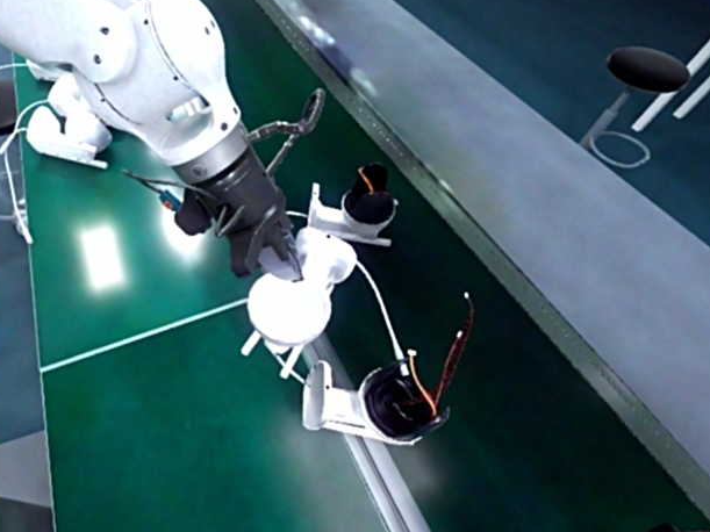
Q: Depth of the white holder near (280, 303) from the viewer in millimeters?
A: 452 mm
Q: Which one is more in the foreground, point (188, 175) or point (672, 508)?
A: point (188, 175)
Q: What's the range from the camera to point (228, 385) in millimeters?
A: 559 mm
